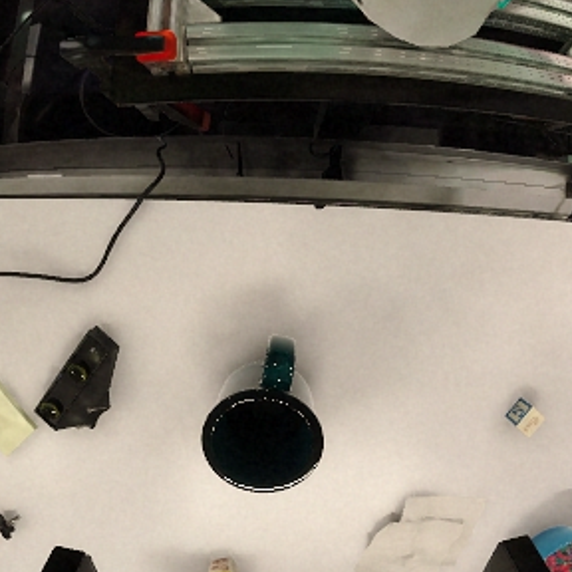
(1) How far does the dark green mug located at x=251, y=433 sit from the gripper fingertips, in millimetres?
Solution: 354
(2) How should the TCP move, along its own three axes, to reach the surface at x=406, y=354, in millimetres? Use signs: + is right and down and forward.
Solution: [135, 119, 318]
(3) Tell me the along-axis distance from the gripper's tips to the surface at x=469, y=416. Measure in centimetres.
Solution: 30.2
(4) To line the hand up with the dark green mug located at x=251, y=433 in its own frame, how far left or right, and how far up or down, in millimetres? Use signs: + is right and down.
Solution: [-25, 196]
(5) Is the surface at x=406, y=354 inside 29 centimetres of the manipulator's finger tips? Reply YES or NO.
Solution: NO
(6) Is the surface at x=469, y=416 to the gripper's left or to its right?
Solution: right
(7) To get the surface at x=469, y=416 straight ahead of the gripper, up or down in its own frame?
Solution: down
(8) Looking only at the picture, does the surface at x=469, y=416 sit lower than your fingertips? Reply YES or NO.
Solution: NO
